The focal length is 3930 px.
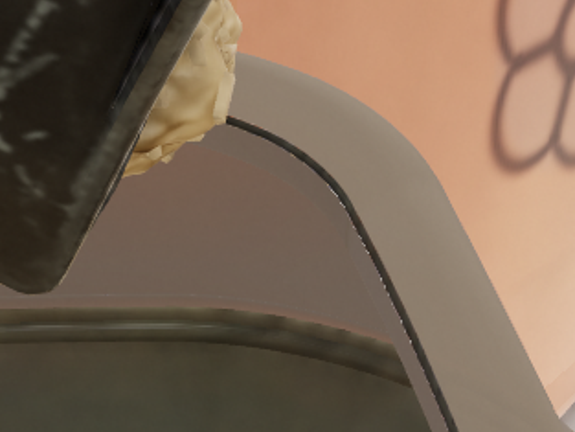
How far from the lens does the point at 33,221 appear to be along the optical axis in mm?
354

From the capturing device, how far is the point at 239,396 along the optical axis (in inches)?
19.85

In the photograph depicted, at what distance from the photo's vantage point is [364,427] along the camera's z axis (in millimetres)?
498

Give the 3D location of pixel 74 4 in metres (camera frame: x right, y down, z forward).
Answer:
(-0.018, -0.018, 0.336)

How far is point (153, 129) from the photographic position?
0.36 m

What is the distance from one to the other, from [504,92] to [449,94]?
0.01 meters

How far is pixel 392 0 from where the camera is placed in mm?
511

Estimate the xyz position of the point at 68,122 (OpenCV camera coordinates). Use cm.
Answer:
(-1.9, -0.8, 34.4)

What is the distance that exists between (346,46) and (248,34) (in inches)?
0.59

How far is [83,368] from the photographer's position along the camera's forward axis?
50.6 centimetres

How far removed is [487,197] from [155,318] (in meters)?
0.06

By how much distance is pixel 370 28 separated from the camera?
20.12 inches

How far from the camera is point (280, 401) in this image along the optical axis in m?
0.50

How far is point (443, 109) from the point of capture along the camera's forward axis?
526mm

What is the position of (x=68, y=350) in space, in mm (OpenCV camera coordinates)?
(-28, 17, 506)
